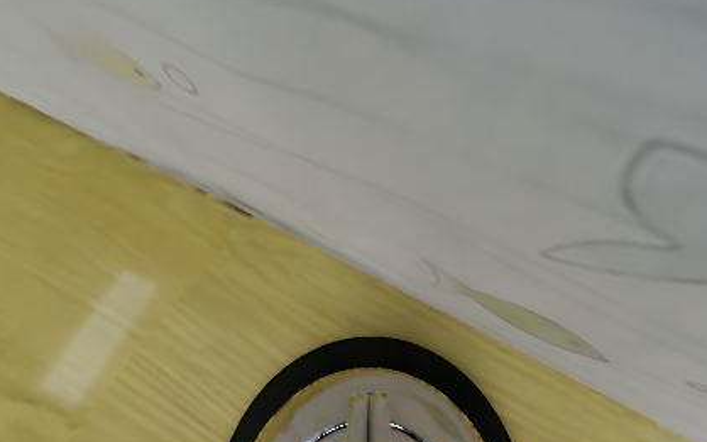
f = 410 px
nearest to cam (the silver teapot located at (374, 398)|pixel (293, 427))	The silver teapot located at (374, 398)
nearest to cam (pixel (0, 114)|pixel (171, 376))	Pixel (171, 376)
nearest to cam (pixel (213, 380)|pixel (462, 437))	Pixel (462, 437)
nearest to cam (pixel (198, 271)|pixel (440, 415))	Pixel (440, 415)
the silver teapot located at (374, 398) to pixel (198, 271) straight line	204 millimetres
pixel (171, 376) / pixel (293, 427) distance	129 millimetres
